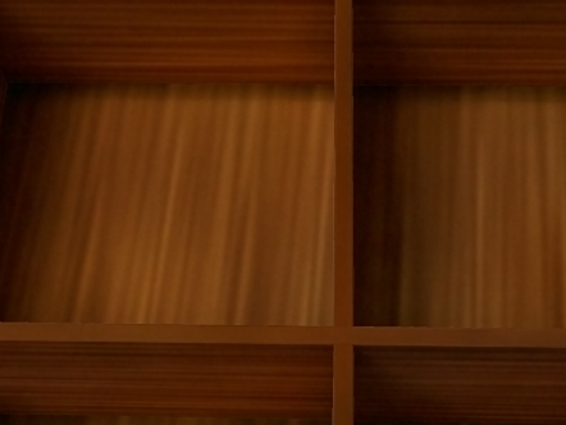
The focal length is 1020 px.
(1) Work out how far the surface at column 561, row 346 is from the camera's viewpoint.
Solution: About 0.169 meters
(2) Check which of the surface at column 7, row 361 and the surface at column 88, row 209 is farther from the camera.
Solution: The surface at column 88, row 209
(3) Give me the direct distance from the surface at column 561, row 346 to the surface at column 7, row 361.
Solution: About 0.098 meters
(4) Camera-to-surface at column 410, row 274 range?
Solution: About 0.228 meters
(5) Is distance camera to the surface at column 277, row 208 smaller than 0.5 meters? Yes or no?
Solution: Yes
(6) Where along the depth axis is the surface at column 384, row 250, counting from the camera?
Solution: About 0.231 meters
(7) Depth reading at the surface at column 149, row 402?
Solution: About 0.204 meters
